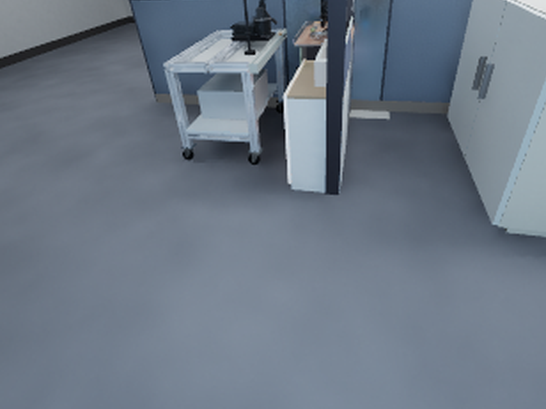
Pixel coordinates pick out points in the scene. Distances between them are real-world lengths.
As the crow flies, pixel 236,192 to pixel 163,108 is 3.8 feet.
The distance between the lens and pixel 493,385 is 2.9 feet.
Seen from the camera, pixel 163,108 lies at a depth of 7.6 feet.
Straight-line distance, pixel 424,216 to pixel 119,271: 3.7 feet.
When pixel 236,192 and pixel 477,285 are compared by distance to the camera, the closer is pixel 477,285.
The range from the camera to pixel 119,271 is 4.0 feet.
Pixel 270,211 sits 4.6 feet from the camera.
